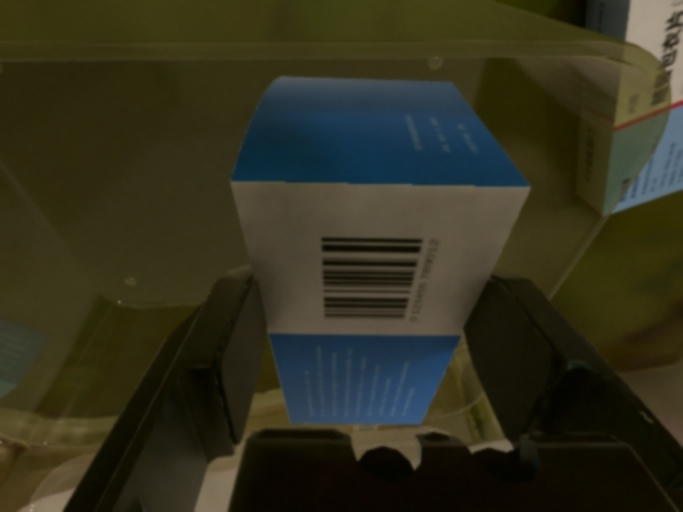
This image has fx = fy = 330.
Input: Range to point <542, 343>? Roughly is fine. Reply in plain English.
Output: Depth: 6 centimeters.
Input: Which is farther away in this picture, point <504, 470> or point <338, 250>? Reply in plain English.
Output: It's point <338, 250>.
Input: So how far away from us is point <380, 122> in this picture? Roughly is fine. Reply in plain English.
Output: It's about 8 centimeters away.
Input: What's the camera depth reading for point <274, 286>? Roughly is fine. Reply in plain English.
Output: 9 centimeters from the camera.
